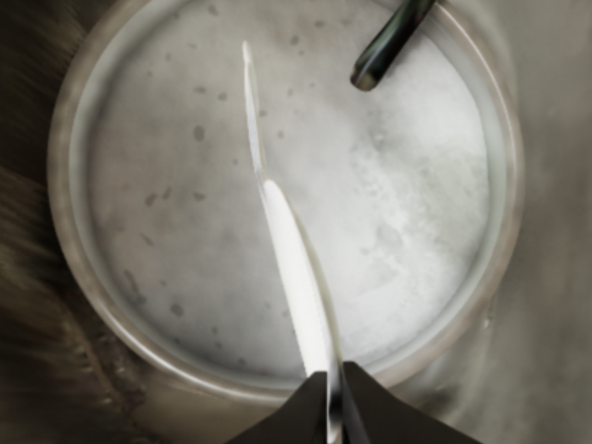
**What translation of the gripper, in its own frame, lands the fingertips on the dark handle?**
Right by 1.5 inches, then up by 3.1 inches, then forward by 9.5 inches

